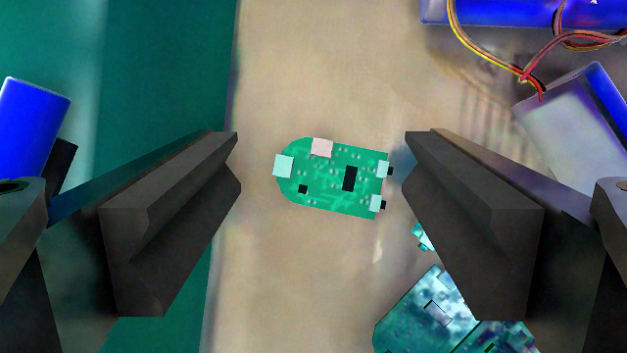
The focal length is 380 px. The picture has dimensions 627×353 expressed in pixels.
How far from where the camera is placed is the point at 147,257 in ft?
0.209

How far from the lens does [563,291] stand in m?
0.050

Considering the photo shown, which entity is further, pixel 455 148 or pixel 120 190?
pixel 455 148

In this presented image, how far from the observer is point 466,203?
0.064 meters

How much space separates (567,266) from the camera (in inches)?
1.93

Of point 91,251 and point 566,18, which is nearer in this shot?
point 91,251

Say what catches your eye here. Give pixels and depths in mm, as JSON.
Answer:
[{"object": "green circuit board", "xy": [305, 163], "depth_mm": 133}]

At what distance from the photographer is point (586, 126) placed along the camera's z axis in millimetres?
111

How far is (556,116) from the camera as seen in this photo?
117 mm

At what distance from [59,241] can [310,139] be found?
9.3cm

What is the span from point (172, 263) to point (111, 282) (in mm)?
11

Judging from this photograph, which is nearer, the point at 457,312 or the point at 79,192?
the point at 79,192

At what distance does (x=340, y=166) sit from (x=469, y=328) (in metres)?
0.070

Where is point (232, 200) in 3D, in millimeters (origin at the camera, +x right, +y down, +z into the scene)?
(-23, 7, 108)

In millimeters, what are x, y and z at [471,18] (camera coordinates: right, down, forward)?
(50, -50, 119)

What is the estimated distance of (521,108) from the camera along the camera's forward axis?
127mm

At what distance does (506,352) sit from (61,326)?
12.8 centimetres

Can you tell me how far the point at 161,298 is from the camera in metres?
0.061
